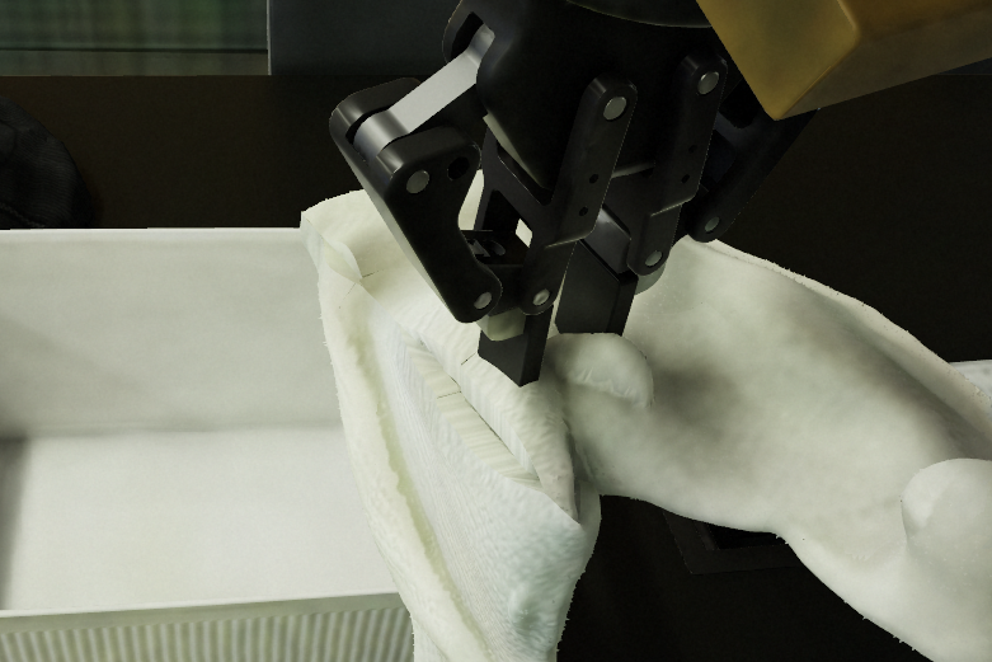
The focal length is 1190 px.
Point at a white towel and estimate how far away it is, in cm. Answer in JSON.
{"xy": [482, 488], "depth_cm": 32.7}
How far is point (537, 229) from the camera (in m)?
0.282
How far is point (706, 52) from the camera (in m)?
0.261
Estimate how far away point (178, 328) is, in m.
0.779
